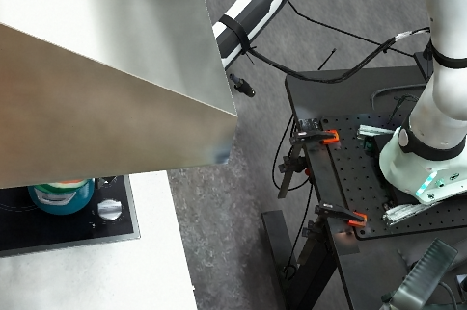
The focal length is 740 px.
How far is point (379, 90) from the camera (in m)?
1.69
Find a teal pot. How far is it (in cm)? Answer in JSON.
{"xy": [58, 200], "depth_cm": 120.5}
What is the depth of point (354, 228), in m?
1.50
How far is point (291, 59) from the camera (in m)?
2.71
